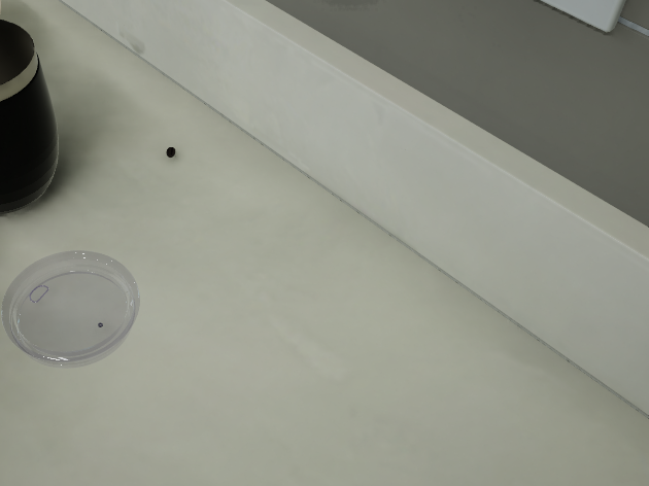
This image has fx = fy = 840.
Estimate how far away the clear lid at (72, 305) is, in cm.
51.9
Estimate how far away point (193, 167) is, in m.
0.61
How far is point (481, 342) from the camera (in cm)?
51.2
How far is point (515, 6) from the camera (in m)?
0.43
